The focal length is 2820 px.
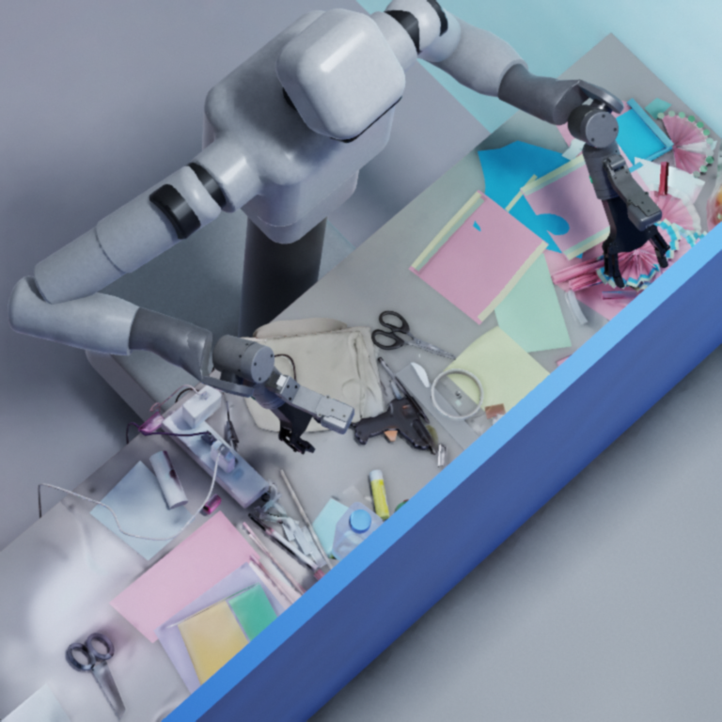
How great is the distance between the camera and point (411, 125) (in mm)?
5614

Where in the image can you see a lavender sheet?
(184,667)

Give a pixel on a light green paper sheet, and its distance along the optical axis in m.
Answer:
(536, 322), 4.705 m

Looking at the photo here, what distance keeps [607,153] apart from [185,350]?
0.749 meters

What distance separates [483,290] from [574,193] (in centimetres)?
24.1

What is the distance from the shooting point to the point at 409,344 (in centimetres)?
467.5

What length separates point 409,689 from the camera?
14.691 ft

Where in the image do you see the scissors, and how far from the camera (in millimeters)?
(102, 674), 4447 millimeters

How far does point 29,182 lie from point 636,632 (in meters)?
1.664

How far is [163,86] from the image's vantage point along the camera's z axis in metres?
5.607

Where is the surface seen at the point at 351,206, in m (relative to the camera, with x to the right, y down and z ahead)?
(-0.019, -0.304, 5.546)

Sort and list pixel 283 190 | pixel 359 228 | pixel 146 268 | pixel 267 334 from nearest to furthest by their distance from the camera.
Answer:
pixel 283 190 < pixel 267 334 < pixel 146 268 < pixel 359 228

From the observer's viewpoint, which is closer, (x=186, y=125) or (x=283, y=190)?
(x=283, y=190)

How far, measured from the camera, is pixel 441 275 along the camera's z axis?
4723 millimetres

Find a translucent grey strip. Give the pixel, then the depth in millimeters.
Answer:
(456,432), 4628 millimeters

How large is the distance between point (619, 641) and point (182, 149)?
155.2cm

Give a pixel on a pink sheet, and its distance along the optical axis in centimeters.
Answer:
(486, 276), 472.6 centimeters

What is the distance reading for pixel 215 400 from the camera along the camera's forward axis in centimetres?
453.1

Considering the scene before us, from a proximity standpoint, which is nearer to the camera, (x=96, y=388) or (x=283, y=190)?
(x=283, y=190)

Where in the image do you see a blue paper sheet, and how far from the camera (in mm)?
[505, 170], 4796 mm

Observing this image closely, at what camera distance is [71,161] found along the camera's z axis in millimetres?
5538

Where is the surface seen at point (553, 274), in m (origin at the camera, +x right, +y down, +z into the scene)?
(0.322, -0.144, 4.731)

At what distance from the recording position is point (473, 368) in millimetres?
4669
